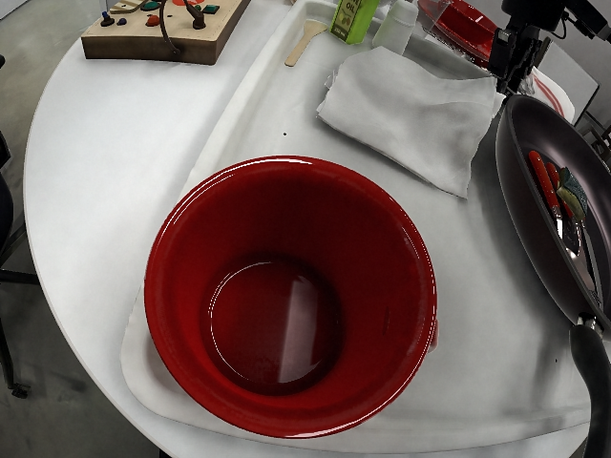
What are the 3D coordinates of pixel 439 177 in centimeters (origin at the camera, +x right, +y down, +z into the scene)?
(10.9, -4.2, 23.1)

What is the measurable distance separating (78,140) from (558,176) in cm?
50.3

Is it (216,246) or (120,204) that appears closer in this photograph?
(216,246)

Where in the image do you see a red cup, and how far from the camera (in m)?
(274,281), 0.163 m

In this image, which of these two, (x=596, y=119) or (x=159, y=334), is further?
(x=596, y=119)

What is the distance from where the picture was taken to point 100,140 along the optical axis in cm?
18.6

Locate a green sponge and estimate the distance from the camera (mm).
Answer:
[567,179], 260 mm

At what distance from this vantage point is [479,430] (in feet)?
0.419

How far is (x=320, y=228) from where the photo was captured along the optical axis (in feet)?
0.447

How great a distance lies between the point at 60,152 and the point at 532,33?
1.660 ft

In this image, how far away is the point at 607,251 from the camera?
28.0cm

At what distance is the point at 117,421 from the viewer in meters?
0.616

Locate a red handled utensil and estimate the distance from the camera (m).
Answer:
(542, 174), 0.280 m

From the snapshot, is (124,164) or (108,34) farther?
(108,34)

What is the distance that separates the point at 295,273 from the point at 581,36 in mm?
1938

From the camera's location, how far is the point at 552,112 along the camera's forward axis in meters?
0.300

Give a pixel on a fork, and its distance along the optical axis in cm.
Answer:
[580, 251], 24.4 cm

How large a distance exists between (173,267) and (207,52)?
234mm

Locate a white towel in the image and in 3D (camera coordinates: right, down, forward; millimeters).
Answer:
(422, 109), at (103, -106, 242)

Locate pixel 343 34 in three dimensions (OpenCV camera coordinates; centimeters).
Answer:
(4.5, -23.0, 31.1)

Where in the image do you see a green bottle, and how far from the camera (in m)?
(361, 14), 0.279 m

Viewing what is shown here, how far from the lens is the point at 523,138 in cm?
31.6

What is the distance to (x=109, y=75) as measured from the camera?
219 millimetres
